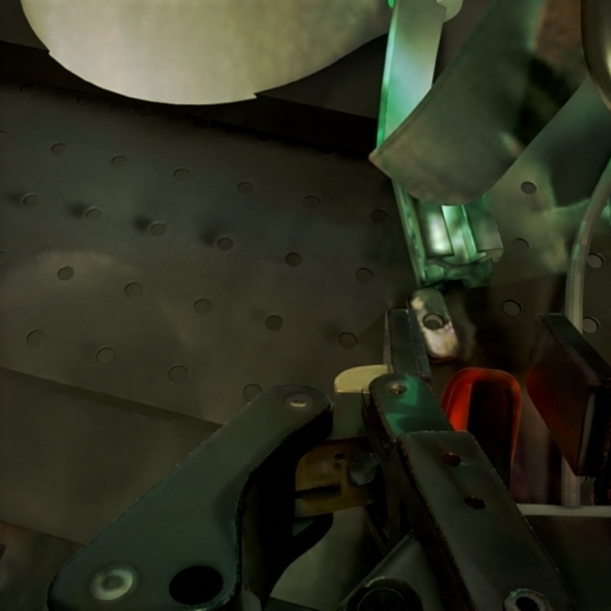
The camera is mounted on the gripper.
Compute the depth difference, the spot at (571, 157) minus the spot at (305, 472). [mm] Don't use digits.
One hundred thirty-seven millimetres.
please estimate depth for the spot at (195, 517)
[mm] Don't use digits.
Ninety-one millimetres.
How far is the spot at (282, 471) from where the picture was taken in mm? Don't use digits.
One hundred six millimetres.
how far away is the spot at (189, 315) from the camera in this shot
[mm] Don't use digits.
Two hundred thirty millimetres.
